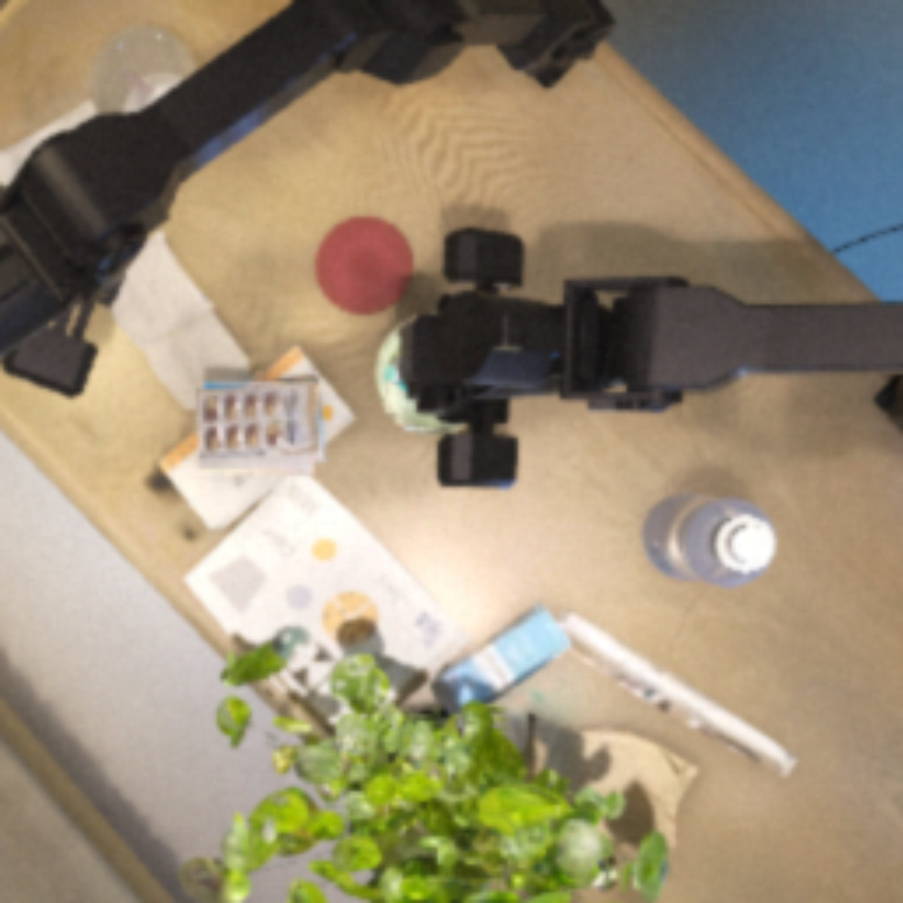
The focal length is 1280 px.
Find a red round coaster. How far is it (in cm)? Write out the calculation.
Location: (362, 267)
Edge pixels: (315, 266), (412, 266)
Apparent span = 412 − 315 = 97 px
Actual span ≈ 8.8 cm
Depth = focal length × actual span ÷ apparent span = 1280 × 8.8 ÷ 97 = 116.1 cm
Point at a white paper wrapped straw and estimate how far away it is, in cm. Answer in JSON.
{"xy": [600, 642], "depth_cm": 115.9}
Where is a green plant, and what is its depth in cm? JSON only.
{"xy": [411, 792], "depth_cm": 96.7}
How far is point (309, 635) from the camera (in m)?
1.18
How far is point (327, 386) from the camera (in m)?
1.12
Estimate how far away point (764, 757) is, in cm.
114.9
